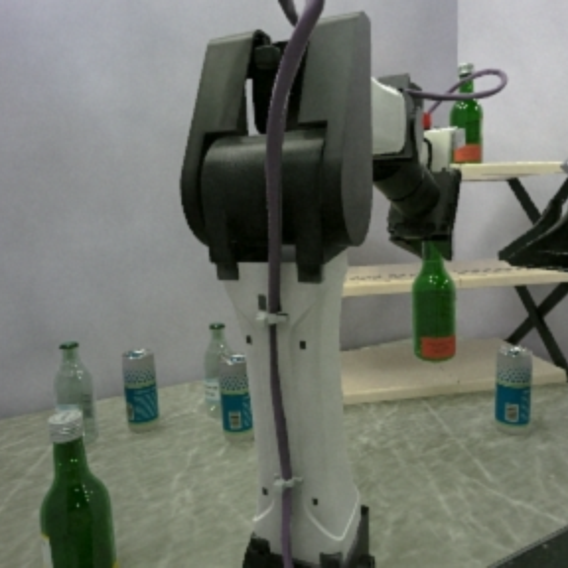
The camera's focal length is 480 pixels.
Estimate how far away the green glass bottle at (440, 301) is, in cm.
63.3
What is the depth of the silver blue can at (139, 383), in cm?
81.4
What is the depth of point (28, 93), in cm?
85.2
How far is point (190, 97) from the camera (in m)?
0.98
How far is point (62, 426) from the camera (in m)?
0.43
